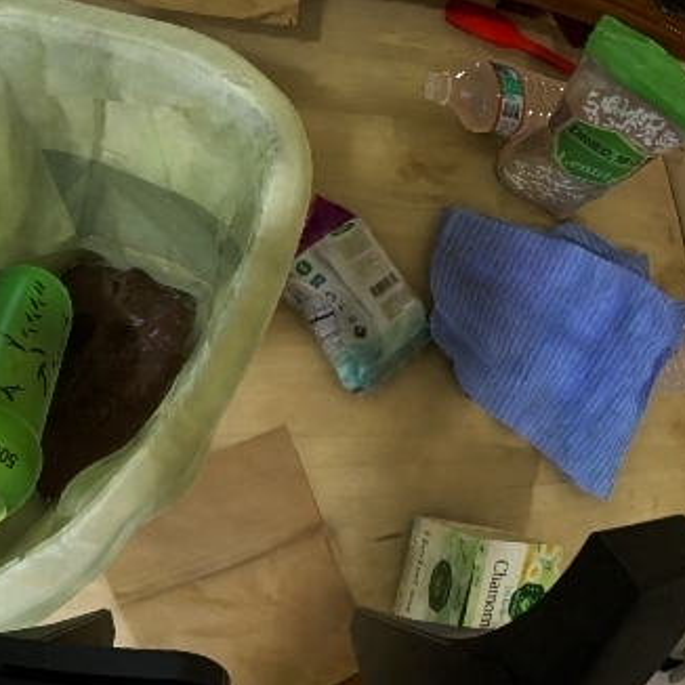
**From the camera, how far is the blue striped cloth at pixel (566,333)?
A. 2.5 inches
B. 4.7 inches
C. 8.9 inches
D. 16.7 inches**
D.

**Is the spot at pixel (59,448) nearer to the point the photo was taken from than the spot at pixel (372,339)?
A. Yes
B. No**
A.

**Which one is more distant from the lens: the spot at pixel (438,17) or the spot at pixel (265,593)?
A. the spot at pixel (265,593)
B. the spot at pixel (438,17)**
B.

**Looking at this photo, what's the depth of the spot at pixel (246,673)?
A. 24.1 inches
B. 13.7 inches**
B.

